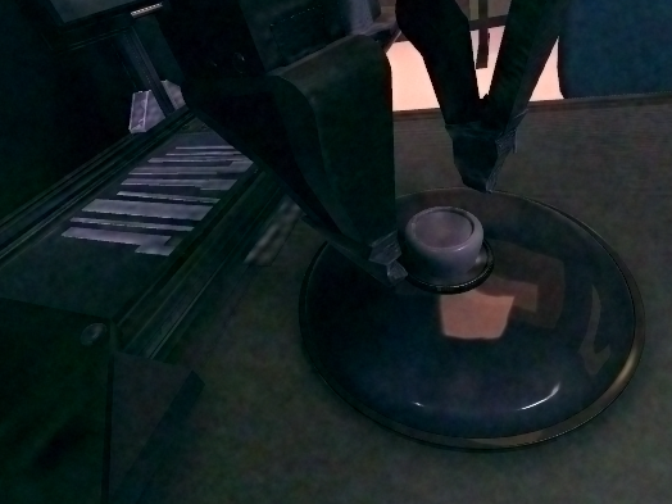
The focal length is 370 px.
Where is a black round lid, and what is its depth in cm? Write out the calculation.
Position in the image: (423, 358)
Opposite edges: (298, 320), (646, 320)
Span in pixels = 646 - 298 = 348 px
Physical span ≈ 11.2 cm
Distance = focal length × physical span / span in pixels = 370 × 11.2 / 348 = 11.9 cm
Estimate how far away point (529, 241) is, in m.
0.135
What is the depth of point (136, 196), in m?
0.280
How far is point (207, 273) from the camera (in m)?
0.179
